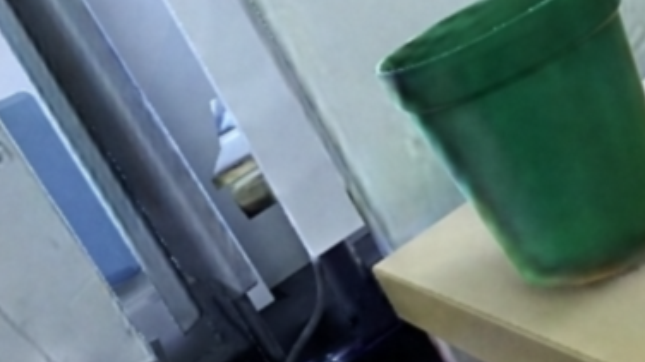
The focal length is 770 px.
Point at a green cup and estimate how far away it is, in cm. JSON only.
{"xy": [520, 62], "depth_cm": 21.0}
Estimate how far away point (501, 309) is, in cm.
25.1
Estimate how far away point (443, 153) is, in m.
0.243
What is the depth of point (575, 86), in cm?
21.5
